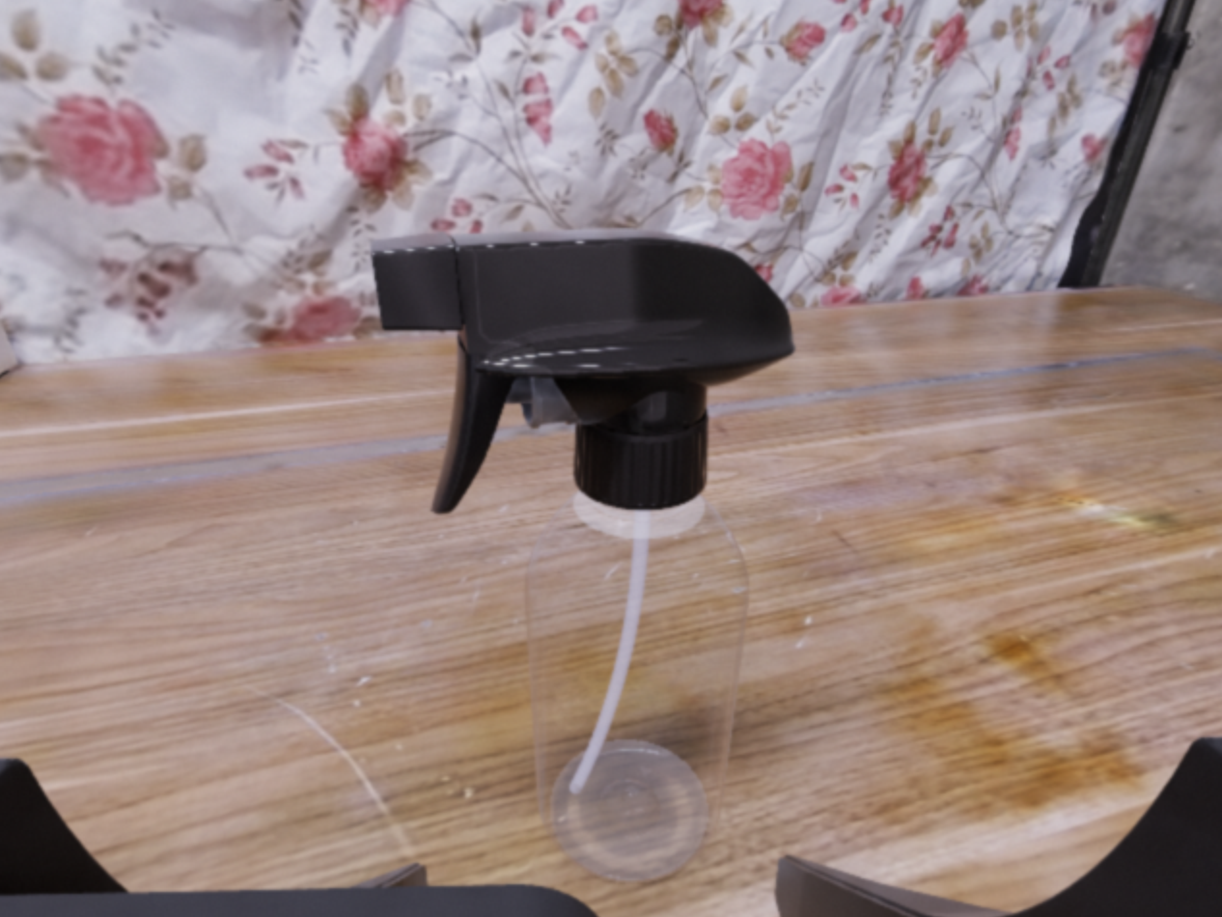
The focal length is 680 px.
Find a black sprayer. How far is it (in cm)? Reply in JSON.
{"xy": [639, 439], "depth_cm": 14.7}
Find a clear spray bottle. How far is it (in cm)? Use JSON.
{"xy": [647, 657], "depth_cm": 15.8}
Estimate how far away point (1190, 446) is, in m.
0.48
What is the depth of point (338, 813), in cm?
22.7
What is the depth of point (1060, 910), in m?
0.06
